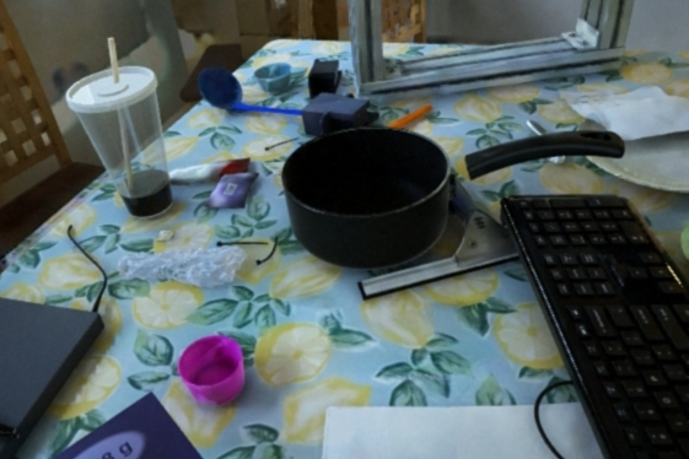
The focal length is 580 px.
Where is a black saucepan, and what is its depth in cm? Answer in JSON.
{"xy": [339, 216], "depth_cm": 58.5}
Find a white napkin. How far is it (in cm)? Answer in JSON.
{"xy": [667, 117], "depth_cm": 74.9}
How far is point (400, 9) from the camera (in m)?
1.844
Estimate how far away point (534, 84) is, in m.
0.946
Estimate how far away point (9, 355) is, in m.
0.580
